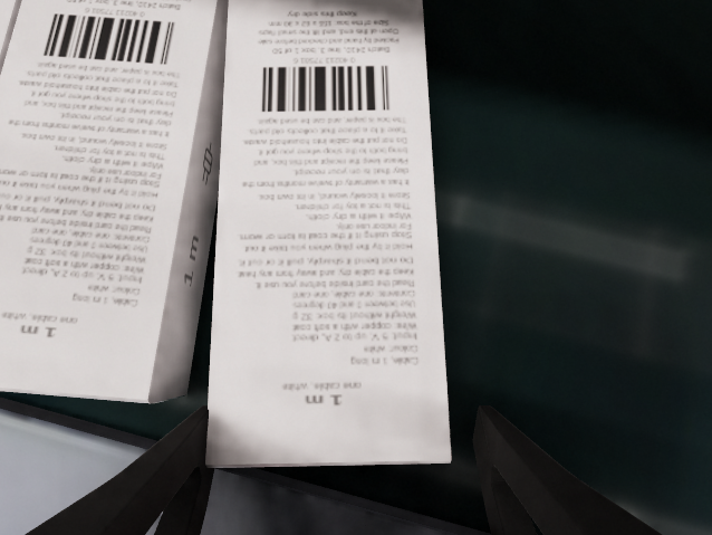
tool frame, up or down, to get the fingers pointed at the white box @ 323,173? up
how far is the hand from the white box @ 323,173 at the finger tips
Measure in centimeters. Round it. 7 centimetres
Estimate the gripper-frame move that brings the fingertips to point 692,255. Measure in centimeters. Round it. 12 centimetres right / 3 centimetres up / 5 centimetres forward
